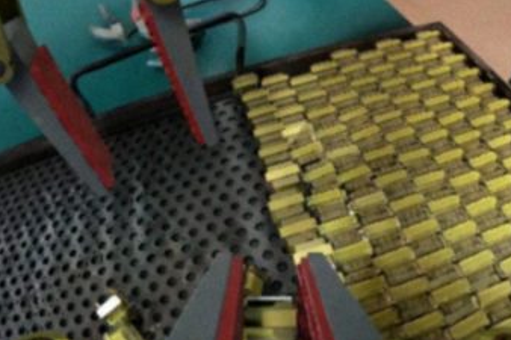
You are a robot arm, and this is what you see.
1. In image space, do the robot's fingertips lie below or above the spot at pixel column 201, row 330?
Above
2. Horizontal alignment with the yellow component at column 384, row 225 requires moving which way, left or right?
right
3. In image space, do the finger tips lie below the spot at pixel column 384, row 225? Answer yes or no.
Yes
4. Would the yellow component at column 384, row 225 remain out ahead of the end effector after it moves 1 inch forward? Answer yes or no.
Yes
